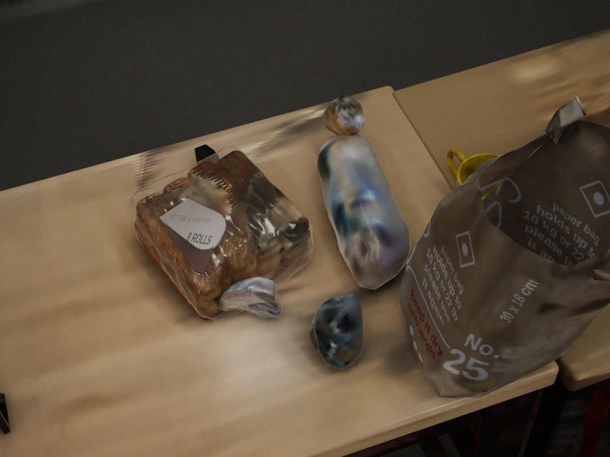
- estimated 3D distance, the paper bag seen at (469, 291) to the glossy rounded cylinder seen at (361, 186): 0.33 m
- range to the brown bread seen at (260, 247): 1.30 m
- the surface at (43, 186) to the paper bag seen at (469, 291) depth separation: 0.42 m
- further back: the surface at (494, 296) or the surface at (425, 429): the surface at (425, 429)
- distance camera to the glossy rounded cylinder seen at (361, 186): 1.37 m
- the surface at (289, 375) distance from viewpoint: 1.27 m
